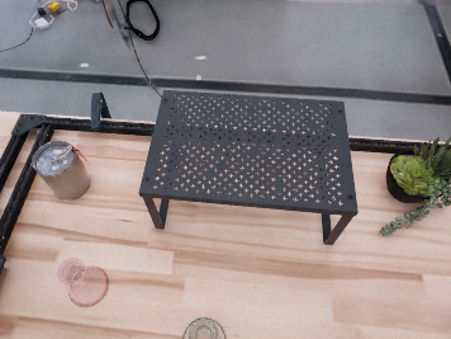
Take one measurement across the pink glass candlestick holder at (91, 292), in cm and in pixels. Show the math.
True size ~ 6.0 cm
Edge pixels: (68, 289), (101, 269)
Size in the image = sqrt((101 - 68)**2 + (289 - 269)**2) = 39 px
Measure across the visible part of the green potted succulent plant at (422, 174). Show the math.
True size ~ 11.8 cm
Edge pixels: (409, 149), (440, 207)
Size in the image = sqrt((440 - 409)**2 + (207 - 149)**2) = 66 px
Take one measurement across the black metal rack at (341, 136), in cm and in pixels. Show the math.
True size ~ 32.1 cm
Edge pixels: (145, 160), (353, 174)
Size in the image = sqrt((353 - 145)**2 + (174 - 160)**2) = 208 px
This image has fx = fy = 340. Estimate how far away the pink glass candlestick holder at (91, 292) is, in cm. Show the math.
Depth = focal length * true size / size in the image = 340 * 6.0 / 39 = 52.3 cm
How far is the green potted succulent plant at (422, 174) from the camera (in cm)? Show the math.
Depth = focal length * true size / size in the image = 340 * 11.8 / 66 = 60.8 cm
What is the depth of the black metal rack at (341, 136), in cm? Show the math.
Depth = focal length * true size / size in the image = 340 * 32.1 / 208 = 52.5 cm
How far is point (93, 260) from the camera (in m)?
0.605
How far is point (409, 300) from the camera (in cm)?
55.8
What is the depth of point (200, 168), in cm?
53.6
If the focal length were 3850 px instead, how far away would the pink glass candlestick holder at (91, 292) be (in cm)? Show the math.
Depth = focal length * true size / size in the image = 3850 * 6.0 / 39 = 592.3 cm
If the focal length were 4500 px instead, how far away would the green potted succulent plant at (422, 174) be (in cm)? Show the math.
Depth = focal length * true size / size in the image = 4500 * 11.8 / 66 = 804.5 cm
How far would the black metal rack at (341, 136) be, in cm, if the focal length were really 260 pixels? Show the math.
Depth = focal length * true size / size in the image = 260 * 32.1 / 208 = 40.1 cm
